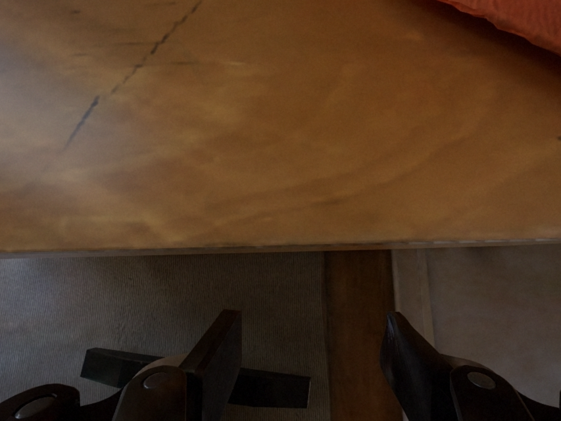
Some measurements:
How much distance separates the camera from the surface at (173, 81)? 0.094 m
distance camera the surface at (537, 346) 0.318 m
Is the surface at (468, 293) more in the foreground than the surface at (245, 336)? yes
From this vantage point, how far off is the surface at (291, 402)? 0.644 m
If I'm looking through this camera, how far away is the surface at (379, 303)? 0.780 m
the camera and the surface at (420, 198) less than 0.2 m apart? yes
